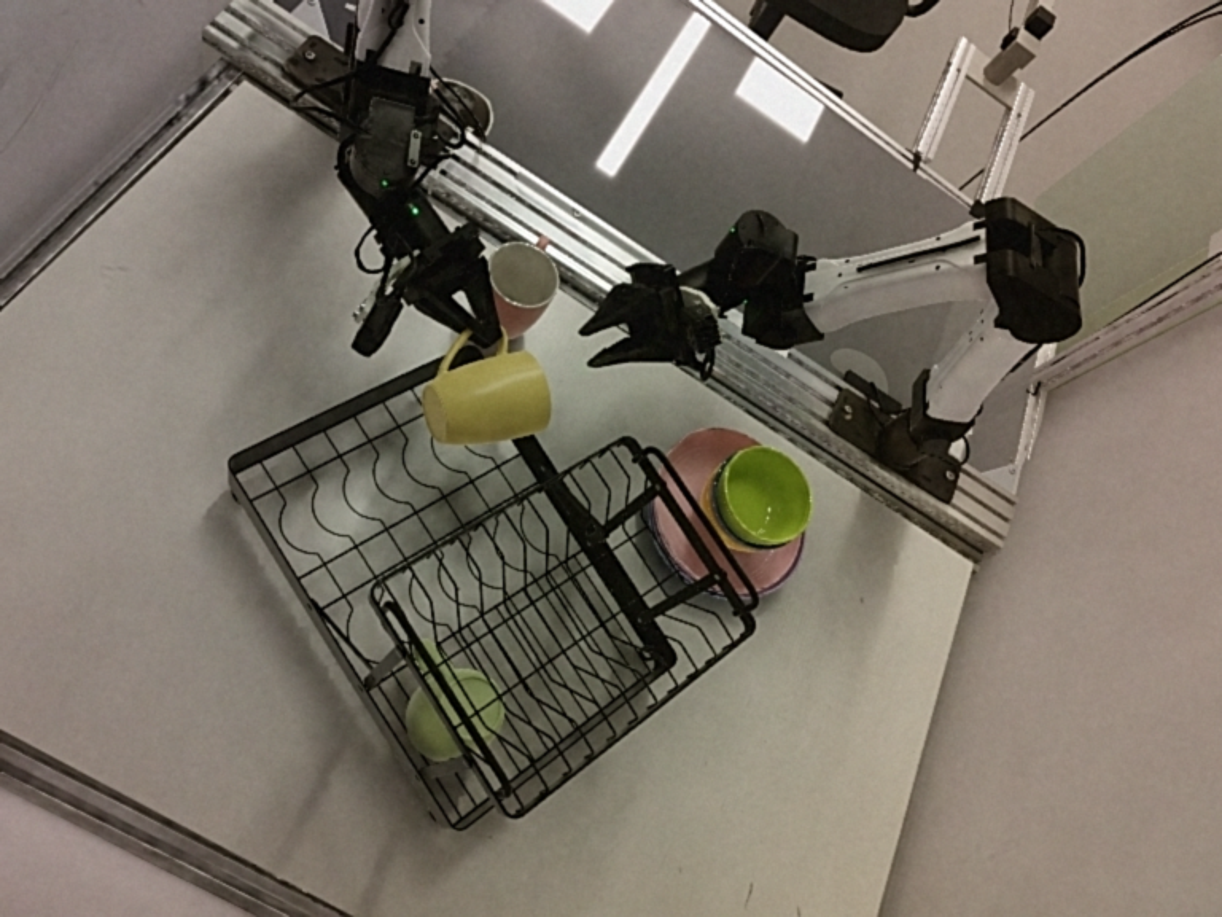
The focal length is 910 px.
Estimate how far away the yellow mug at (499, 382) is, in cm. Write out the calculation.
True size ≈ 11.7 cm
Edge pixels: (421, 394), (545, 376)
Size in the image = √((545 − 421)² + (394 − 376)²) = 125 px
Distance from the camera = focal length × true size / size in the image = 910 × 11.7 / 125 = 85.2 cm
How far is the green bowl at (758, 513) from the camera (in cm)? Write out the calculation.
True size ≈ 11.2 cm
Edge pixels: (728, 461), (800, 533)
Size in the image = √((800 − 728)² + (533 − 461)²) = 102 px
Distance from the camera = focal length × true size / size in the image = 910 × 11.2 / 102 = 99.9 cm
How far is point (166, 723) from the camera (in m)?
0.818
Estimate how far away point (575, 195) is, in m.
1.194
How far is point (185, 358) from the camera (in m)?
0.935
